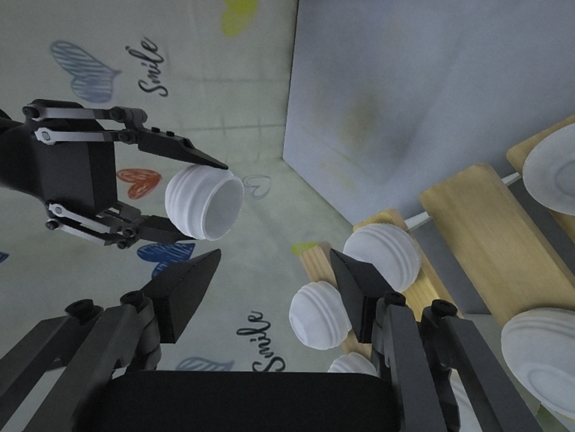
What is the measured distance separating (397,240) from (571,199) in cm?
9.6

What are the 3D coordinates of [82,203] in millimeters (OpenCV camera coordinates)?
(-153, -9, 158)

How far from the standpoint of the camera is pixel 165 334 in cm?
7.9

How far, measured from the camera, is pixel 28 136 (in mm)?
138

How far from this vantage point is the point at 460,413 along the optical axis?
142mm

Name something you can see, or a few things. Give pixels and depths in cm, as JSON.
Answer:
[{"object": "white pot", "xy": [306, 316], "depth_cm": 18.7}]

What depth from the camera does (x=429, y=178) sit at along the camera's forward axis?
27.8 centimetres

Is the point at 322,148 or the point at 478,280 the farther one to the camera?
the point at 322,148

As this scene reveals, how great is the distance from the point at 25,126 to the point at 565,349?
0.352m

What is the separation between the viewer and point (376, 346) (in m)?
0.070

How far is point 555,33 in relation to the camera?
0.167m

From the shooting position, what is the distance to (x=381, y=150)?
0.323m

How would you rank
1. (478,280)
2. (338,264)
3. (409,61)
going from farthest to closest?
(409,61) > (478,280) > (338,264)

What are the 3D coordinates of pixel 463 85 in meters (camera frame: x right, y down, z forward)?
(0.185, -0.136, 0.222)

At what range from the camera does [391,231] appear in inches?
6.60

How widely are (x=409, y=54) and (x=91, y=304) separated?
356 millimetres

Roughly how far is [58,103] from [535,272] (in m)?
0.340

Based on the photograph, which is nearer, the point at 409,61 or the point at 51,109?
the point at 51,109
